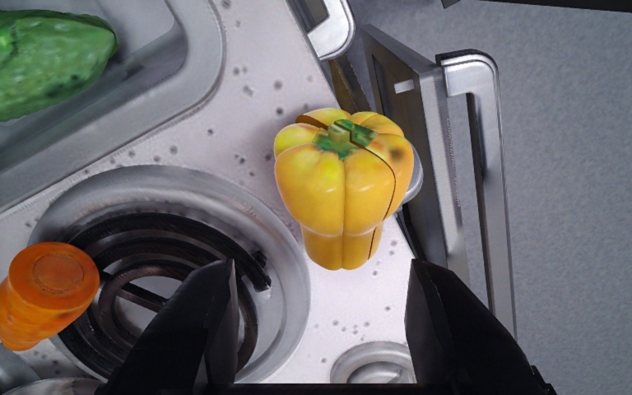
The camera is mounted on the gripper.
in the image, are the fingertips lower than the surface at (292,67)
yes
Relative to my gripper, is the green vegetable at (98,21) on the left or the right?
left
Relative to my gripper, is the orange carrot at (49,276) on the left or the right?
left
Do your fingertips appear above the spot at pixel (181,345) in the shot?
yes
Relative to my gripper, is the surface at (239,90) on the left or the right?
left
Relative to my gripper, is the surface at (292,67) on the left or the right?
left
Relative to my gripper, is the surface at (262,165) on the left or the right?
left
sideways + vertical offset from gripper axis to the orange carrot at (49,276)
10.4 centimetres to the left / 1.5 centimetres down
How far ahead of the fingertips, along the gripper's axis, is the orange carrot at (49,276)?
about 2.8 centimetres
